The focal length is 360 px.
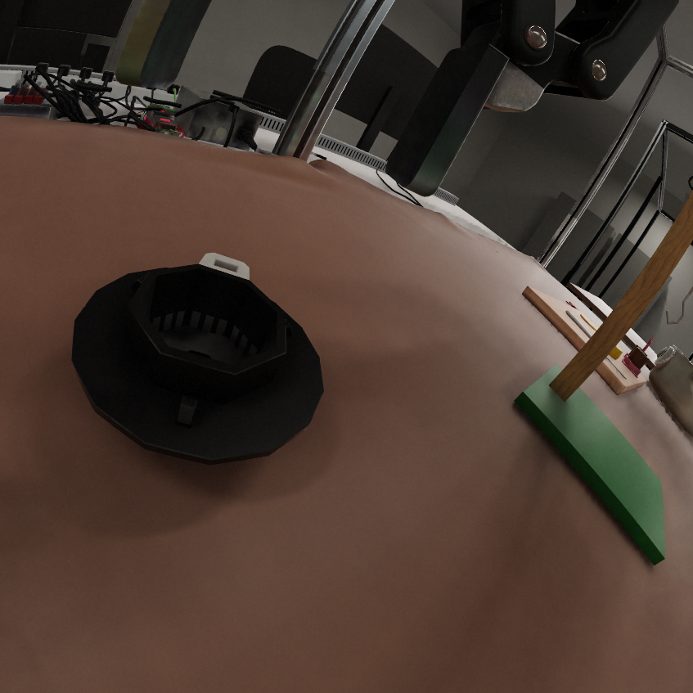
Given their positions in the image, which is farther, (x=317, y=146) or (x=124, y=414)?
(x=317, y=146)

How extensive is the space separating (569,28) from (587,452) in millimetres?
246

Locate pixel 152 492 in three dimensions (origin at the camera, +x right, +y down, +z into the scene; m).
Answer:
(-0.056, 0.043, 0.086)

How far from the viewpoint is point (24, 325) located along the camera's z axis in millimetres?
97

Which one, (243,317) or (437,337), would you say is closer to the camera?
(243,317)

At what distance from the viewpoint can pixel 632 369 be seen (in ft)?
1.75

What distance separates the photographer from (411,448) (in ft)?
0.50

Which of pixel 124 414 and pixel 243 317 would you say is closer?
pixel 124 414

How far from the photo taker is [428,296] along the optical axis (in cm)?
31.1

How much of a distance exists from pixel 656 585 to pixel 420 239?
19.03 inches

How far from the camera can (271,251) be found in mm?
235

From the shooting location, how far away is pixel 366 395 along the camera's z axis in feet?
0.55

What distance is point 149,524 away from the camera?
0.08 metres

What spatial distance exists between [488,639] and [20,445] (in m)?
0.16

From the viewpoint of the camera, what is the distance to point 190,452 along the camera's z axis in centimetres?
7.3

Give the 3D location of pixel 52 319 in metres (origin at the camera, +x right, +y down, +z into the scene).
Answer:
(-0.115, -0.009, 0.107)

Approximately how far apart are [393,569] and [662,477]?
0.41 metres
